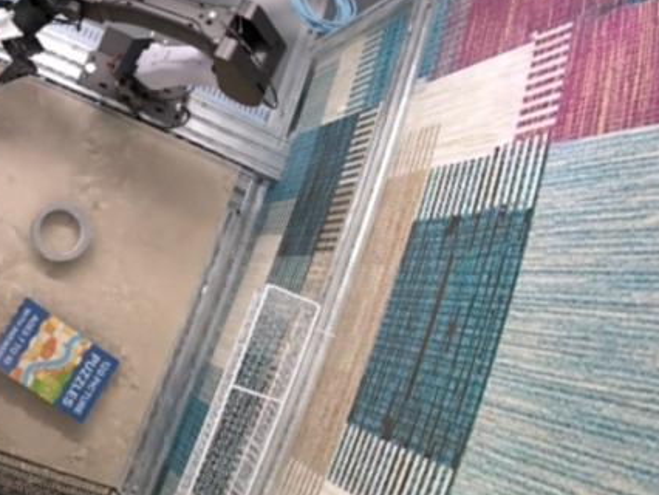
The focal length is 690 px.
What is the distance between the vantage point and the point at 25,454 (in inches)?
41.74

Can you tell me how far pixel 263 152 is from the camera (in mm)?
1296

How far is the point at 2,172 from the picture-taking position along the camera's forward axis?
3.470ft

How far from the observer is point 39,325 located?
1056 millimetres

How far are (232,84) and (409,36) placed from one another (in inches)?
11.30

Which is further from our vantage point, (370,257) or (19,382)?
(19,382)

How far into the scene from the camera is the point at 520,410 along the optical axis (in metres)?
0.569

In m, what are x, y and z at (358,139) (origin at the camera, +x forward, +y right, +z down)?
(1.081, 0.047, -0.168)

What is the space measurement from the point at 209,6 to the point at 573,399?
0.622m

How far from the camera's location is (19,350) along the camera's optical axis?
1028mm

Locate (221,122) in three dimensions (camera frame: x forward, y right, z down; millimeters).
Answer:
(1257, -196, -232)

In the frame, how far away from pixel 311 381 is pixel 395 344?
156 millimetres

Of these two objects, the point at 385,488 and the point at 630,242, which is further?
the point at 385,488

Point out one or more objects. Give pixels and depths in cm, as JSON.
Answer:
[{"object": "white wire mesh basket", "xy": [263, 288], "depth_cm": 89.1}, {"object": "blue puzzle book", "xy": [40, 344], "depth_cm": 105.3}]

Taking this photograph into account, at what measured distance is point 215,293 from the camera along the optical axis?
127.4 cm

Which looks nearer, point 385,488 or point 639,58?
point 639,58

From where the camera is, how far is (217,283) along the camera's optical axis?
4.185 ft

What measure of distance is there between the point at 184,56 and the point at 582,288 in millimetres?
652
